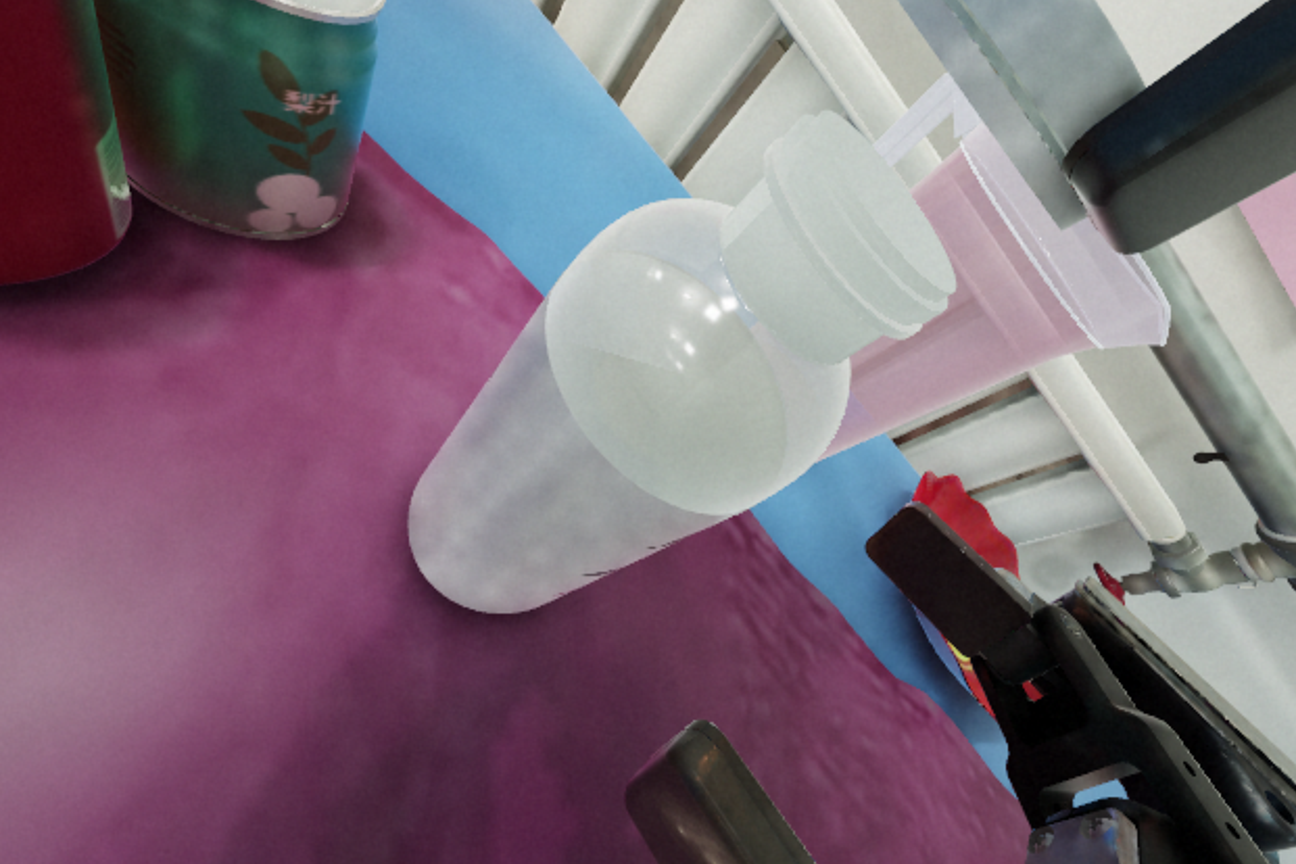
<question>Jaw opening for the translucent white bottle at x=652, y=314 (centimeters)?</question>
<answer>5.7 cm</answer>
